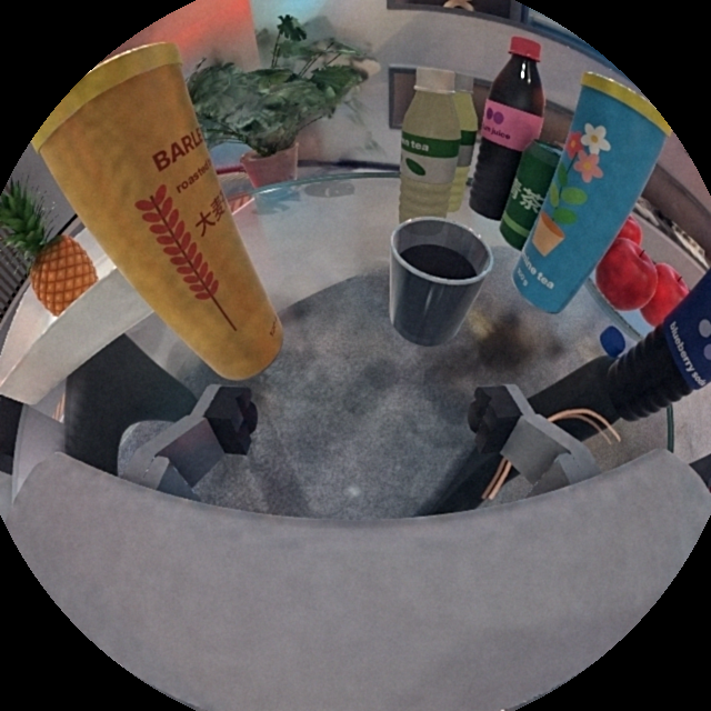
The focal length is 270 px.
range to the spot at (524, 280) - 197 millimeters.
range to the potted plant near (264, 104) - 523 millimeters.
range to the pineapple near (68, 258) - 173 millimeters.
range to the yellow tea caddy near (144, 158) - 52 millimeters.
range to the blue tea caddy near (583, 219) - 118 millimeters.
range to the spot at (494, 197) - 235 millimeters.
